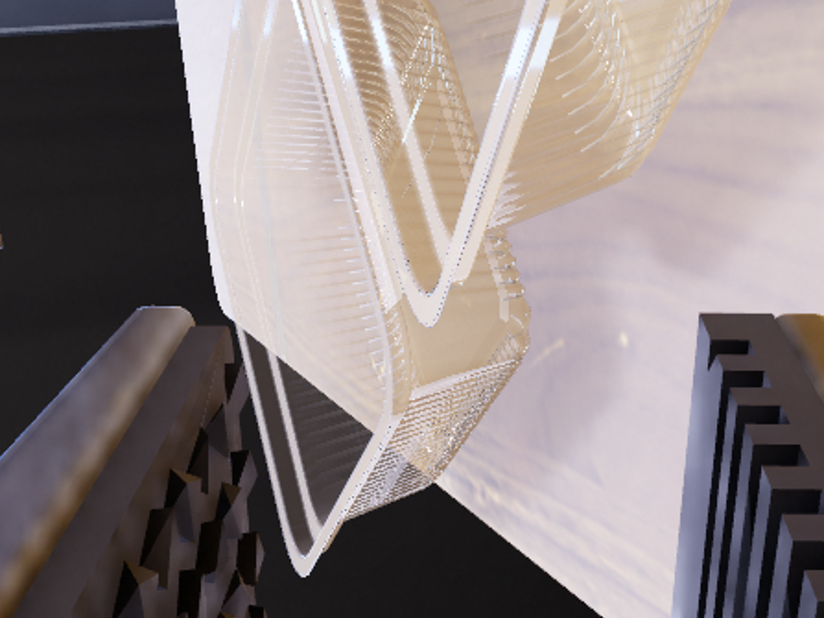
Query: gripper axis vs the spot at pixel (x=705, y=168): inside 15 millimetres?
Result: No.
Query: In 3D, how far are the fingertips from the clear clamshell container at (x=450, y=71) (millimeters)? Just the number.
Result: 169
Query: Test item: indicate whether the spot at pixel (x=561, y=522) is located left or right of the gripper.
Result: right
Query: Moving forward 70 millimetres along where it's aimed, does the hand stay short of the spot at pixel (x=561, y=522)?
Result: Yes.
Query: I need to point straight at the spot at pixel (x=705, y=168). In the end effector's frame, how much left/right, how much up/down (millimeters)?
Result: right 35, then down 14
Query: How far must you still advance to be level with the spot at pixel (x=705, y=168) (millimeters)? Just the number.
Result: 135
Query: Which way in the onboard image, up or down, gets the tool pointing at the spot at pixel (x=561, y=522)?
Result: down
